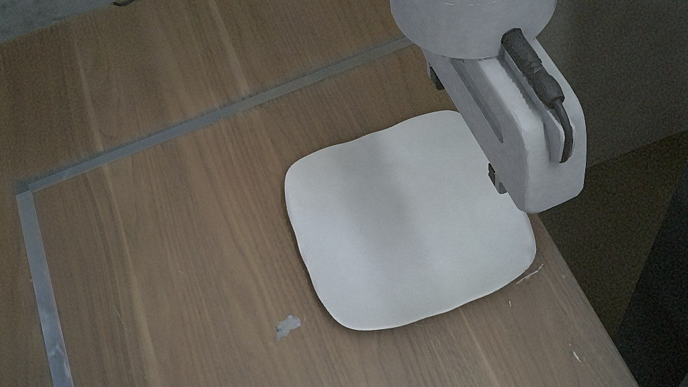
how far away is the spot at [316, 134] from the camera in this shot 88.4 cm
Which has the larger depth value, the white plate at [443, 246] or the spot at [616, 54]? the spot at [616, 54]
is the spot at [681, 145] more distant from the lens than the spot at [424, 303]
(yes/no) yes
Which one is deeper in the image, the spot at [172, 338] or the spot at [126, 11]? the spot at [126, 11]
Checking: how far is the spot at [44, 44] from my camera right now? 100.8 cm
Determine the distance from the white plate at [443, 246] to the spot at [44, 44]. 56.1 cm
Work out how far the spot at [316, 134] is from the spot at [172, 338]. 26.1 cm
